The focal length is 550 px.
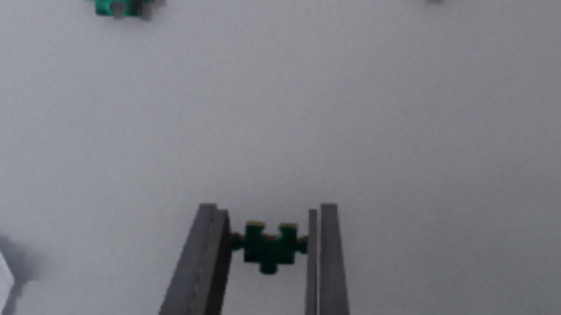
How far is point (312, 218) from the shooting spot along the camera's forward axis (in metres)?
0.133

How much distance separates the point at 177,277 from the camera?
121mm

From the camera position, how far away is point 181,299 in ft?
0.380

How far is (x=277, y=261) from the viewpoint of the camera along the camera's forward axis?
0.480ft

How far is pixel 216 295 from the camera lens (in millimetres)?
125

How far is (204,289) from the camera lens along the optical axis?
0.387 ft
